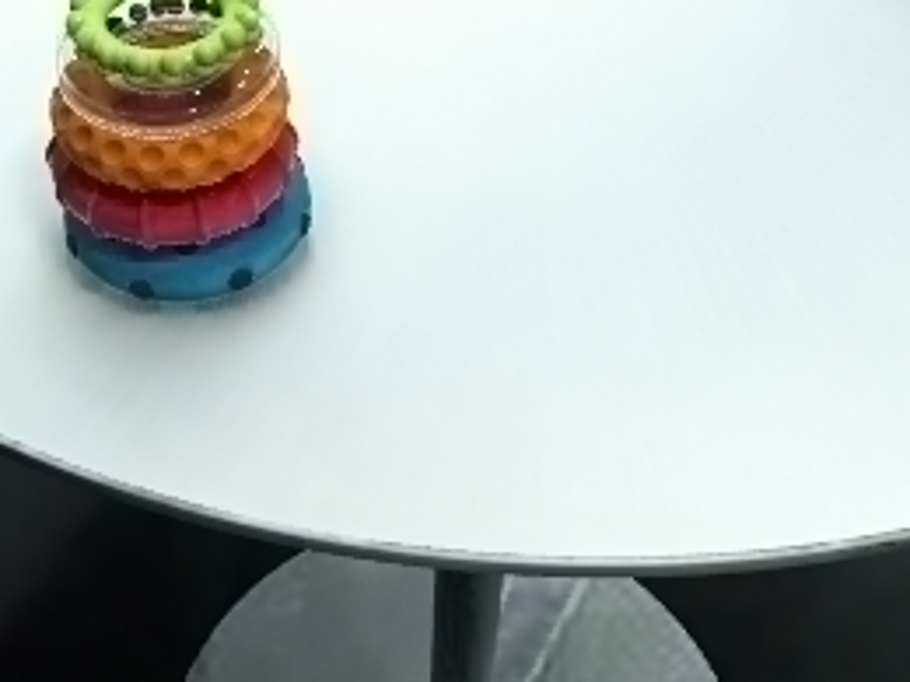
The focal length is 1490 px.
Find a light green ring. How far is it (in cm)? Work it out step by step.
Position in the image: (152, 64)
Endpoints: (67, 29), (258, 11)
Apparent span = √((258 - 67)² + (29 - 11)²) = 192 px
Real span ≈ 6.7 cm
Distance = focal length · real span / apparent span = 1490 · 6.7 / 192 = 52.0 cm
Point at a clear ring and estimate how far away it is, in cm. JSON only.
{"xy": [215, 110], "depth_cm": 51.4}
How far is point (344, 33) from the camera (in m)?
0.699
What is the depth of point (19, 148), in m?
0.640
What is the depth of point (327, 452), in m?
0.518
